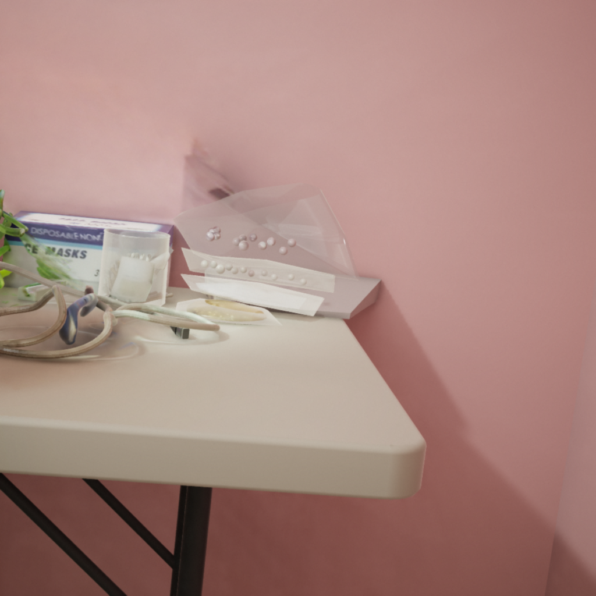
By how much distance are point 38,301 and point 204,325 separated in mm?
168

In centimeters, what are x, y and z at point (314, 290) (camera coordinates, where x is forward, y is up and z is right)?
(142.0, 0.9, 2.1)

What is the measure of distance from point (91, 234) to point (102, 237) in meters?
0.013

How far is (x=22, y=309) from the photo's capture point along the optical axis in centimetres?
112.0

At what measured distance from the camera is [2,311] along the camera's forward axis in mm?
1112

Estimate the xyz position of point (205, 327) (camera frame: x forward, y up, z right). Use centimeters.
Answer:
(115.2, -3.1, -9.5)

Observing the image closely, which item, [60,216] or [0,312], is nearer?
[0,312]

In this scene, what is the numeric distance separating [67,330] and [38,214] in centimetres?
41.1

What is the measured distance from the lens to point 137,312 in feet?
3.627

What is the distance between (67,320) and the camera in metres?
1.047

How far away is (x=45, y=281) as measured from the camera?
1243 millimetres

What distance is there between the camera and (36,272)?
4.367 ft

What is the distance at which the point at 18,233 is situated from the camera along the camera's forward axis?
1.223 metres

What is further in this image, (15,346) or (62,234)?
(62,234)

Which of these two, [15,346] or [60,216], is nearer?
[15,346]

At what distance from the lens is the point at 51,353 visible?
3.321 feet

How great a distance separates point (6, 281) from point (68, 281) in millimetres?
71
